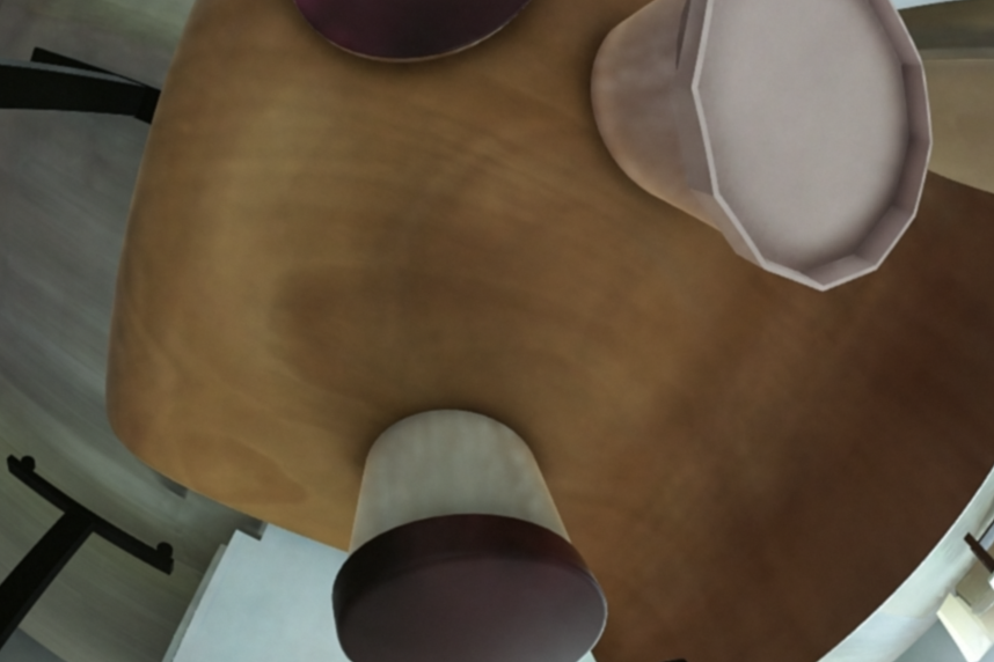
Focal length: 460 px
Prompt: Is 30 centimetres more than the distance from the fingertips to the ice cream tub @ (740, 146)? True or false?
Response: True.

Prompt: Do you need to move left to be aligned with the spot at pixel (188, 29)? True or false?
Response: True.

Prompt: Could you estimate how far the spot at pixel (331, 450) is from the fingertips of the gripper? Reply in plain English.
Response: Something like 13.5 centimetres.

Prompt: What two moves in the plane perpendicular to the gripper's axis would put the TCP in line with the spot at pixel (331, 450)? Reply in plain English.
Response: The alignment correction needed for the spot at pixel (331, 450) in the gripper frame is 6.1 centimetres to the left and 1.9 centimetres down.

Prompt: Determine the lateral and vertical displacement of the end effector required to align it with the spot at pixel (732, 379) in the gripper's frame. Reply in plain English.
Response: 13.9 centimetres to the right and 1.7 centimetres up should do it.

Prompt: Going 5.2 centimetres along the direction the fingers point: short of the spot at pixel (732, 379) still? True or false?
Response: True.

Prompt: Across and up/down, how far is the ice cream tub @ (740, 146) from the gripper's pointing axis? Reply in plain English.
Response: The in-plane displacement from the gripper axis to the ice cream tub @ (740, 146) amounts to 6.3 centimetres to the right and 11.9 centimetres up.

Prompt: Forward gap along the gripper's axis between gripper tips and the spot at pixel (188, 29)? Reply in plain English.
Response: 13.2 centimetres forward.

